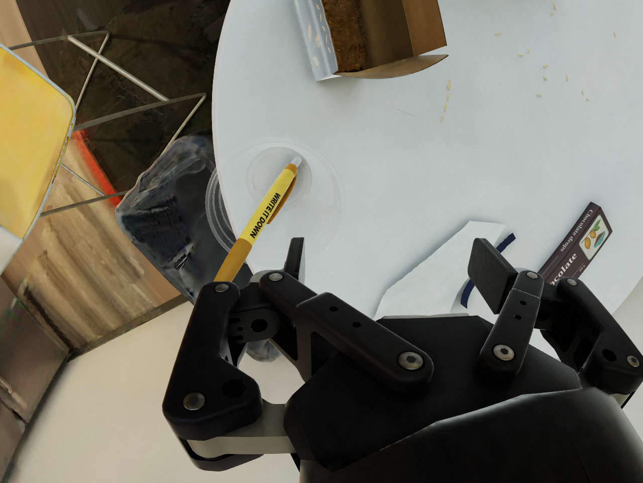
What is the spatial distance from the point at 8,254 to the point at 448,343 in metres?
0.838

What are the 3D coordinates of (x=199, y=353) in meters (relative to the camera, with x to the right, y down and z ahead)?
(-0.032, 0.029, 0.078)

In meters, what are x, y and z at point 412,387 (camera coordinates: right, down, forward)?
(0.020, 0.033, 0.066)

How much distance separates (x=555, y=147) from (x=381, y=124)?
0.205 m

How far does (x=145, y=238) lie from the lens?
608 mm

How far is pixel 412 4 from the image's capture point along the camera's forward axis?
104 millimetres

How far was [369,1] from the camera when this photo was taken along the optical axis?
0.156 m

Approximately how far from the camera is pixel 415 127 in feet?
0.863

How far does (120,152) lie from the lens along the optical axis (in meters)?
1.197

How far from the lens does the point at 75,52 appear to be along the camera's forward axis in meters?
0.960

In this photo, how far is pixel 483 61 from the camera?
23.8 centimetres

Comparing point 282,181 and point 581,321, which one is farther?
point 282,181

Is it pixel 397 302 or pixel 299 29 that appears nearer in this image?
pixel 299 29

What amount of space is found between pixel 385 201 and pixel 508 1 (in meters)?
0.236

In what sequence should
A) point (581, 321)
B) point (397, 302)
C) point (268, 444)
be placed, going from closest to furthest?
1. point (268, 444)
2. point (581, 321)
3. point (397, 302)

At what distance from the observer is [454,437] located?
0.035 metres

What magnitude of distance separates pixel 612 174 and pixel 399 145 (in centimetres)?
31.7
